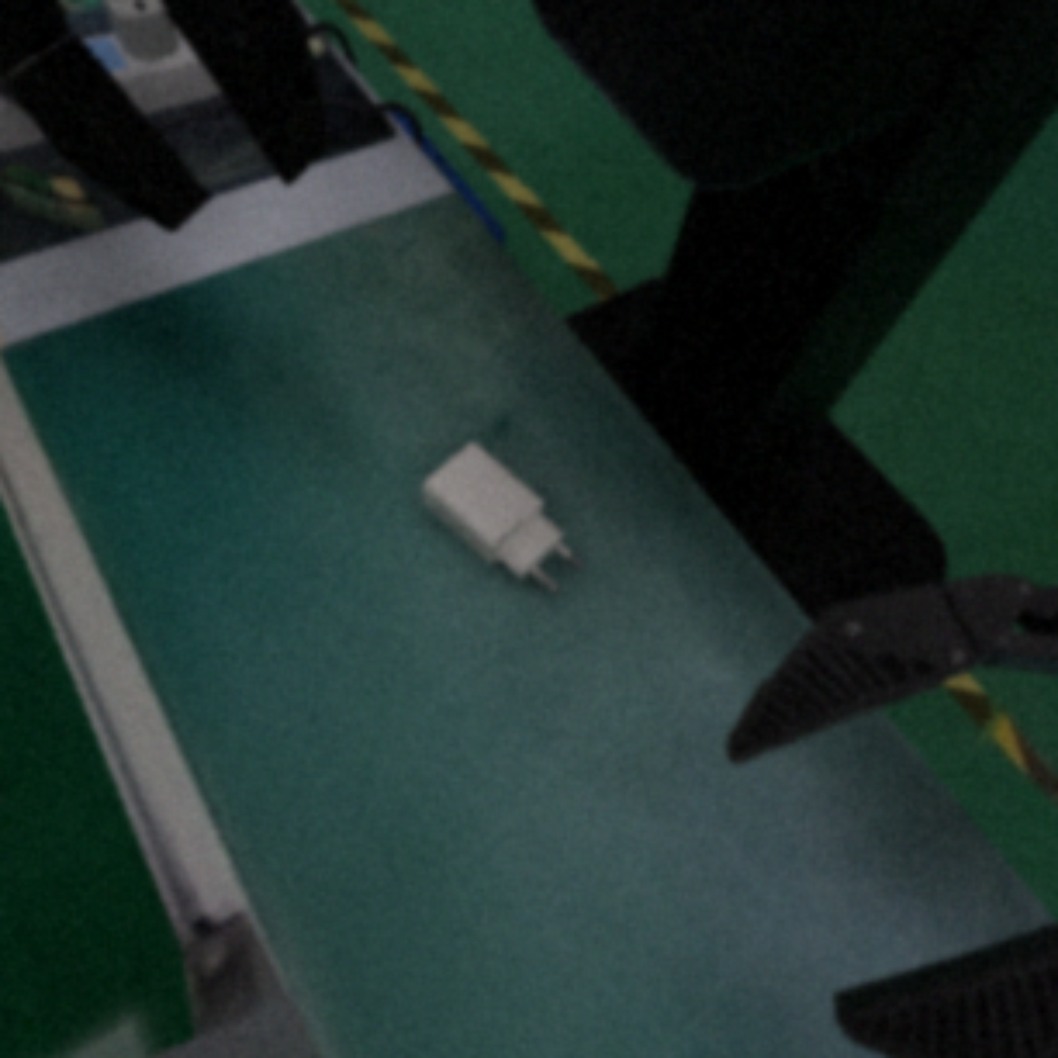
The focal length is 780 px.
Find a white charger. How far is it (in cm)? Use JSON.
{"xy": [482, 520], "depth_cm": 39.9}
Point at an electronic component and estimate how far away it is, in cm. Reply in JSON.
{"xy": [84, 212], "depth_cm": 47.5}
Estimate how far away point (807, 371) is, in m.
0.67
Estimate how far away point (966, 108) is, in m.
0.40
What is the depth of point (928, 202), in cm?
52.7
